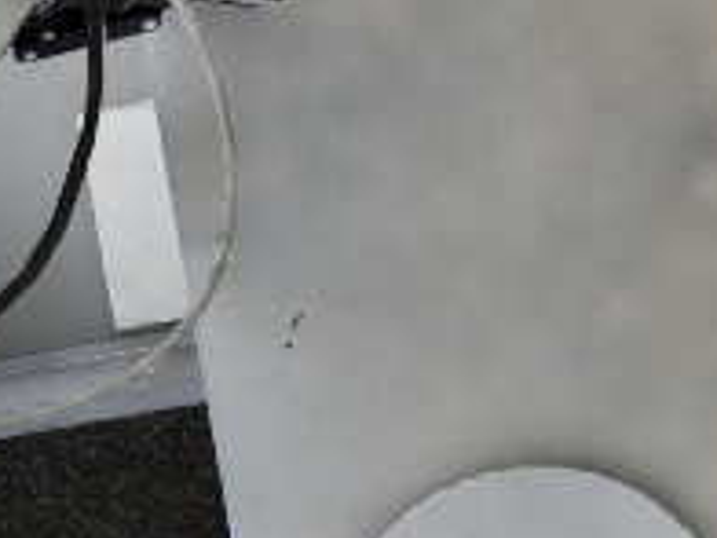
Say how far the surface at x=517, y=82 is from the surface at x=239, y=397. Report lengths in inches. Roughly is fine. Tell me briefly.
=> I get 7 inches.
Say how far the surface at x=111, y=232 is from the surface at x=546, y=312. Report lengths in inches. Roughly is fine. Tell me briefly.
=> I get 10 inches.
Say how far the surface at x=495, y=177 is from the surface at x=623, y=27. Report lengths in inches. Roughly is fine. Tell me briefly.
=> I get 3 inches.
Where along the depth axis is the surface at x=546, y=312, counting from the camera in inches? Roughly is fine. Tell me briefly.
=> Close to 37 inches.
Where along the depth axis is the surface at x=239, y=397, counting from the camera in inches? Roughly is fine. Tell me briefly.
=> 37 inches, roughly.
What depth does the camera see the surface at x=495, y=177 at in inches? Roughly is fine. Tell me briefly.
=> Its depth is about 37 inches.
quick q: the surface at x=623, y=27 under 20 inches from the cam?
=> no
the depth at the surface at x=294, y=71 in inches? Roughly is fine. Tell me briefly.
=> 37 inches, roughly.
